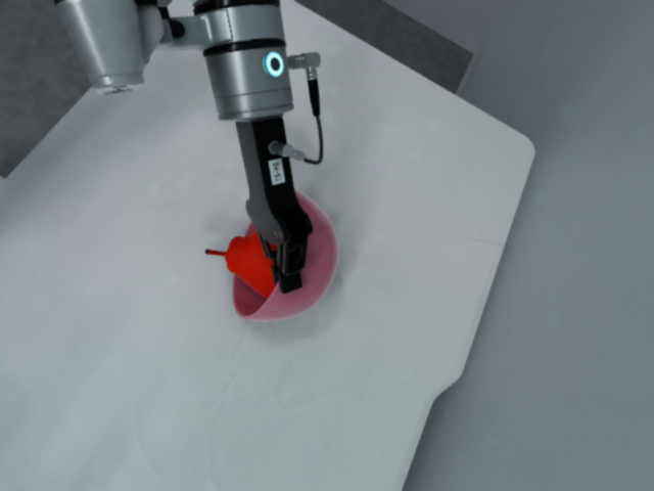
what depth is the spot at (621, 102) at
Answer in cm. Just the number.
47.9

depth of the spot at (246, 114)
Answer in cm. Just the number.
25.1

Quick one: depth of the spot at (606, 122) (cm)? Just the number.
48.7

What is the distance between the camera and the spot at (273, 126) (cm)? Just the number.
26.5

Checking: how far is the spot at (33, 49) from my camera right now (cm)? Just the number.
125.5

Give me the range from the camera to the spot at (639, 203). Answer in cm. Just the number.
36.8

